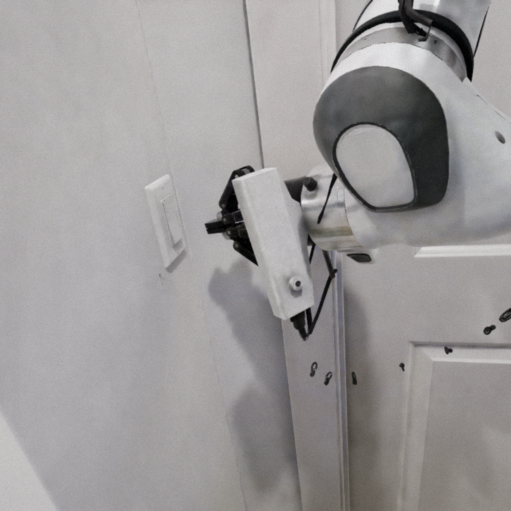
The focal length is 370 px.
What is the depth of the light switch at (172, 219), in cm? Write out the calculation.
Real size ≈ 6.2 cm
Edges: (167, 198), (177, 241)
Size in the image = √((177 − 167)² + (241 − 198)²) = 44 px
Distance from the camera = focal length × real size ÷ size in the image = 370 × 6.2 ÷ 44 = 52.1 cm
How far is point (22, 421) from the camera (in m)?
0.276
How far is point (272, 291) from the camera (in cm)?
33.5
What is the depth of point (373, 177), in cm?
25.3
